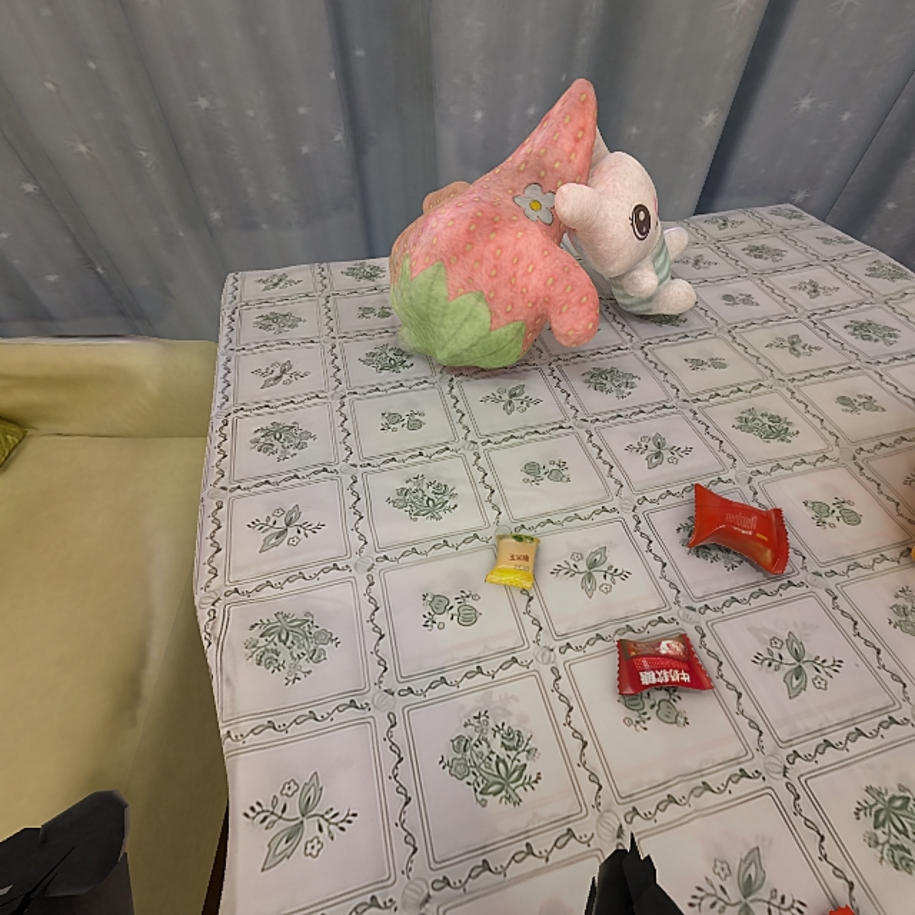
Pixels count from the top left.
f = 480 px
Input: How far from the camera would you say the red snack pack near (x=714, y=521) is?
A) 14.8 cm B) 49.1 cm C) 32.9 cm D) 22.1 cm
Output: C)
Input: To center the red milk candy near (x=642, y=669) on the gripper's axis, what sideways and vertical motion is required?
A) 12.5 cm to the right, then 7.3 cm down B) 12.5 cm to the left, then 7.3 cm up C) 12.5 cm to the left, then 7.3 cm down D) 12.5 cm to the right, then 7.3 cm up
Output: A)
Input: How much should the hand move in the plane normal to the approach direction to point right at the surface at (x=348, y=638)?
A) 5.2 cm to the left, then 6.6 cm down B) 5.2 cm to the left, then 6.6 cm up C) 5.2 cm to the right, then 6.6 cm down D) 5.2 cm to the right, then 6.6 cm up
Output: A)
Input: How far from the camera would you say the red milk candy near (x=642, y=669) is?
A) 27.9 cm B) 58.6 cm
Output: A)
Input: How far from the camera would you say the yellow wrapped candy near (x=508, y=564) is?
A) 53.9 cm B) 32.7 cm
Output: B)
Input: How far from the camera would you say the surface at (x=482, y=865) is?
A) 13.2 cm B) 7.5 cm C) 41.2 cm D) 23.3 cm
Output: D)
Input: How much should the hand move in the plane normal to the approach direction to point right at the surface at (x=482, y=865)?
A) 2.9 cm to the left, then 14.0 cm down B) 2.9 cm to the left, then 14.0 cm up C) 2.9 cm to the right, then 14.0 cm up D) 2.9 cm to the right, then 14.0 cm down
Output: D)
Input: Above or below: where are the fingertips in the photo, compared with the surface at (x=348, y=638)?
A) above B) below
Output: B)
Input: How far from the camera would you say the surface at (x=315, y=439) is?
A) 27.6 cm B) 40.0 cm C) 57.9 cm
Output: B)
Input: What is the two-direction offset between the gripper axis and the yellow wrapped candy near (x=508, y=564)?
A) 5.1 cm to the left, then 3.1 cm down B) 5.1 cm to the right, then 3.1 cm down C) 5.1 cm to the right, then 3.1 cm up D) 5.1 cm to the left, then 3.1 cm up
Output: B)
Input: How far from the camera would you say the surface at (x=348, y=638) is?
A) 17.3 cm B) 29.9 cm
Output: B)
